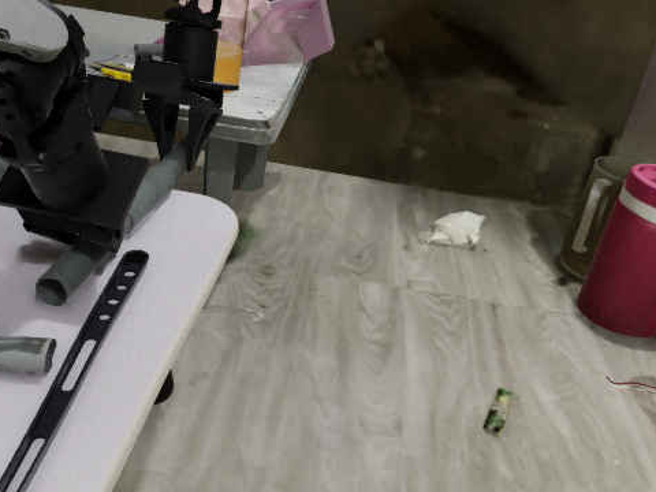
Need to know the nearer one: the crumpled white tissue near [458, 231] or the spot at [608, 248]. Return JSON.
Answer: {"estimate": "spot at [608, 248]"}
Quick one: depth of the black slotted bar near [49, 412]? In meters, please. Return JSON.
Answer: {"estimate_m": 0.429}
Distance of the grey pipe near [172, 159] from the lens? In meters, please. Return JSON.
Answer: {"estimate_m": 0.730}
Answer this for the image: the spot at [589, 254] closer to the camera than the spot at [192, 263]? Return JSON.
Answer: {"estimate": false}
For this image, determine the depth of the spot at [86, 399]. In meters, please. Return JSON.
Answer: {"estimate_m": 0.447}
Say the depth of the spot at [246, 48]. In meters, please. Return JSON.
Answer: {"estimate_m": 1.056}
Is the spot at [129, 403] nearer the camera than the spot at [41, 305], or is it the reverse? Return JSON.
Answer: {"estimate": "spot at [129, 403]"}
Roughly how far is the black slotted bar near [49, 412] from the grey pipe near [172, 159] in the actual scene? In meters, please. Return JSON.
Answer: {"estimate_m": 0.362}
